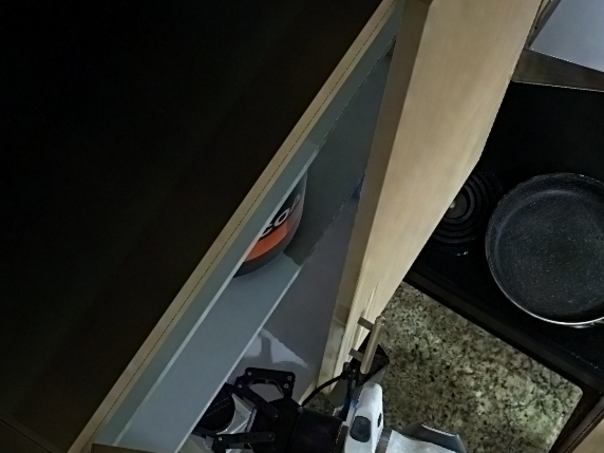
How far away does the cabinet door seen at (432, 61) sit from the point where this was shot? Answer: 129 cm.
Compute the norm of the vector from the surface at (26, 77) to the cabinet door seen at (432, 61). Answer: 37 cm.
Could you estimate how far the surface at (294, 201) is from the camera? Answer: 164 cm.
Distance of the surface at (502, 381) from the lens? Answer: 273 cm.
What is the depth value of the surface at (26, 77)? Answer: 105 cm.
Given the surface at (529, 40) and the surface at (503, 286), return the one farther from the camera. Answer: The surface at (503, 286).
